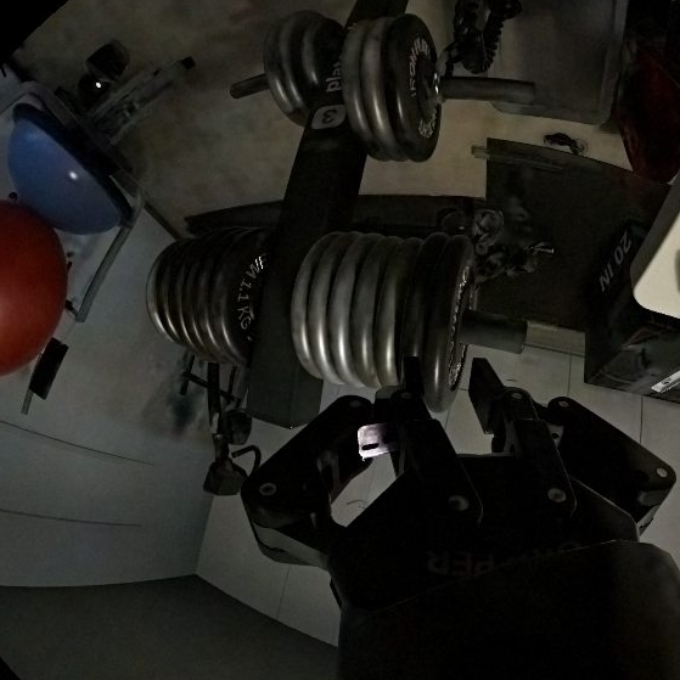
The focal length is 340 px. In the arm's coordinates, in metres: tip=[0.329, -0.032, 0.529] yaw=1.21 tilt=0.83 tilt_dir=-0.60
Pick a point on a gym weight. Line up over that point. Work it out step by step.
Gym weight: at (436, 372)
Spot straight below the gripper: (492, 61)
Error right in the picture ≈ -0.002 m
Error up in the picture ≈ -0.024 m
Picture right, in the arm's axes = (cos(yaw), sin(yaw)) = (cos(1.21), sin(1.21)) = (0.353, 0.936)
Picture up, in the arm's axes = (-sin(yaw), cos(yaw)) = (-0.936, 0.353)
Move = error right × picture right + error up × picture up = -0.002 × (0.353, 0.936) + (-0.024) × (-0.936, 0.353) = (0.022, -0.010) m
New position = tip + move = (0.329, -0.032) + (0.022, -0.010) = (0.351, -0.042) m
Length of the move = √(0.022² + (-0.010)²) = 0.024 m
Already lined up (within 0.02 m)? 0.024 ≥ 0.02, so no
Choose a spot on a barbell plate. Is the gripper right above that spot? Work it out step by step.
Barbell plate: at (319, 314)
Spot straight below the gripper: (492, 61)
Error right in the picture ≈ -0.082 m
Error up in the picture ≈ -0.030 m
Picture right, in the arm's axes = (cos(yaw), sin(yaw)) = (cos(1.21), sin(1.21)) = (0.353, 0.936)
Picture up, in the arm's axes = (-sin(yaw), cos(yaw)) = (-0.936, 0.353)
Move = error right × picture right + error up × picture up = -0.082 × (0.353, 0.936) + (-0.030) × (-0.936, 0.353) = (-0.001, -0.087) m
New position = tip + move = (0.329, -0.032) + (-0.001, -0.087) = (0.328, -0.119) m
Length of the move = √((-0.001)² + (-0.087)²) = 0.087 m
Lined up (within 0.02 m)? 0.087 ≥ 0.02, so no
